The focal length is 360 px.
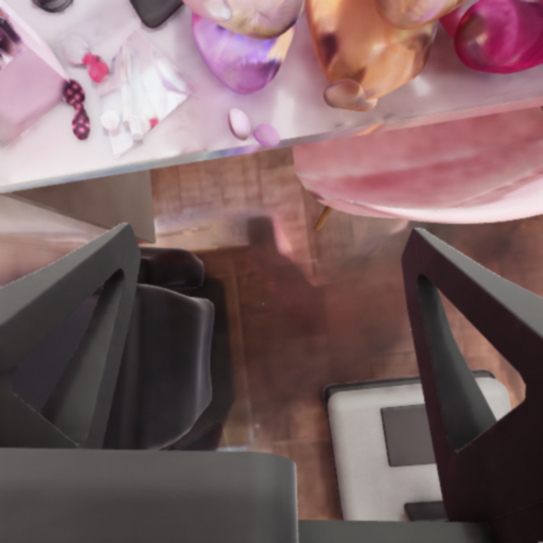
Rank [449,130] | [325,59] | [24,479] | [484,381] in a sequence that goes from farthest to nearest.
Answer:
[484,381], [449,130], [325,59], [24,479]

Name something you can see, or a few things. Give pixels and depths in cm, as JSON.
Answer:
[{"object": "small white cap", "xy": [108, 124], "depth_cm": 47.2}, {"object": "pink hair accessory", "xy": [100, 67], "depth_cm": 48.1}]

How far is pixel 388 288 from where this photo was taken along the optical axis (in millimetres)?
1161

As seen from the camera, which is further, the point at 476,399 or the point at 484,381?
the point at 484,381

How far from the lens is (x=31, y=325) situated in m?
0.07

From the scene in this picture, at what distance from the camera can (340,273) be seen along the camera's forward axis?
46.59 inches

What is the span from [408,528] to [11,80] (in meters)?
0.57

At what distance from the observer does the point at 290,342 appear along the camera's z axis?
1.19 metres

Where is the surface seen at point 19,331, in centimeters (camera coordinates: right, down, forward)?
(-4.7, 1.1, 6.7)

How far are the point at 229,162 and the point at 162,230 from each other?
337mm

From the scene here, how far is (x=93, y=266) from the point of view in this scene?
0.299 ft

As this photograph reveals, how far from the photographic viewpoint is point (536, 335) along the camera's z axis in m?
0.06

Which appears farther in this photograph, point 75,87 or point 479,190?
point 479,190

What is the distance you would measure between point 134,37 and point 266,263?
2.631 ft

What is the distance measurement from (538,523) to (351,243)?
1.15 meters

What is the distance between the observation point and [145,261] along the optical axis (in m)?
0.86

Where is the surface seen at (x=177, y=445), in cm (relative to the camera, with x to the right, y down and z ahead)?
(-31.7, 59.0, 120.8)

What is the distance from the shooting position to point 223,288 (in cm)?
122.9
